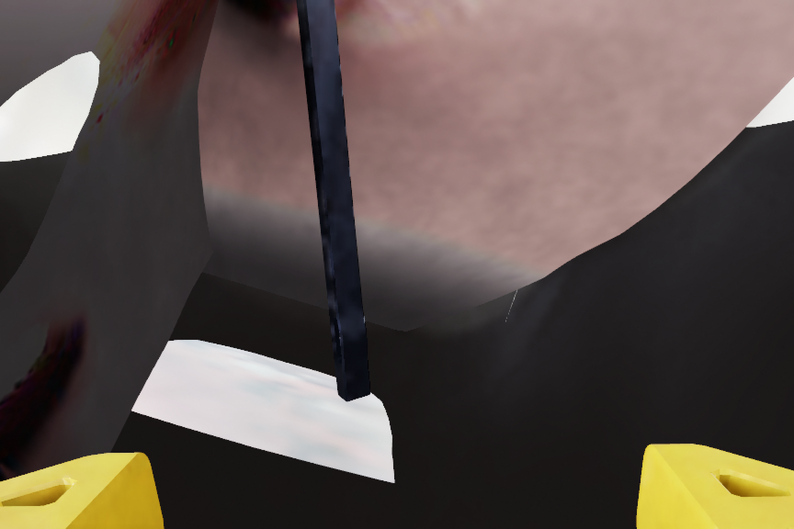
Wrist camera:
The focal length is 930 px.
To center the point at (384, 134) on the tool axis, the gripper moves 9 mm left and 81 mm down.
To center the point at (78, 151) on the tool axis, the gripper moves 101 mm left and 48 mm down.
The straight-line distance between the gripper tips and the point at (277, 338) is 360 mm.
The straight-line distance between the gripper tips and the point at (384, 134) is 292 mm.
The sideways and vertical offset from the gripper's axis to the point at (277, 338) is 63 mm left and 195 mm down.
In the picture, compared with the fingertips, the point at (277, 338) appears higher.
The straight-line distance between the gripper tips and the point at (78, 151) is 221 mm.
